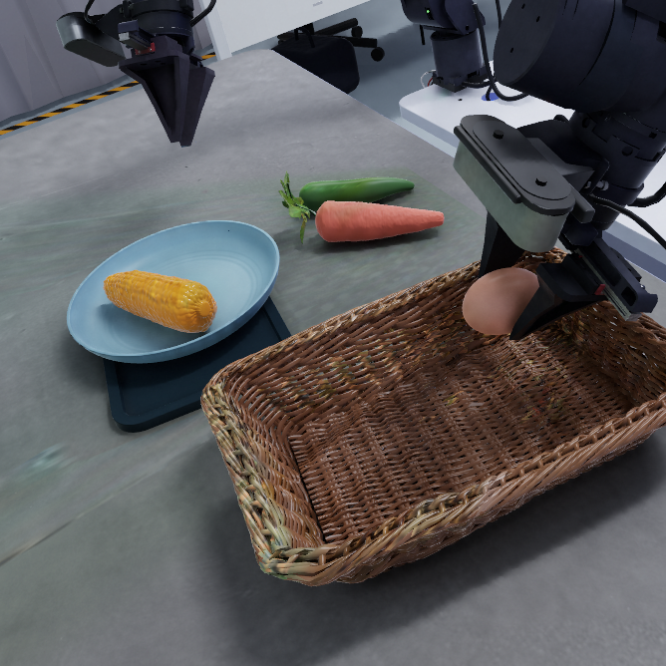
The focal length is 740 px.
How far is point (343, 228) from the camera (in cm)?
72.7
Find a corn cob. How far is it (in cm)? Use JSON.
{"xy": [146, 302], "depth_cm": 64.3}
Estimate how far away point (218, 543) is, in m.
0.494
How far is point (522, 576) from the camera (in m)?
0.435
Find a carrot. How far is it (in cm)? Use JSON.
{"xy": [386, 221], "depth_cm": 71.9}
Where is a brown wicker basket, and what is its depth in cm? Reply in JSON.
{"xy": [430, 529], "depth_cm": 39.1}
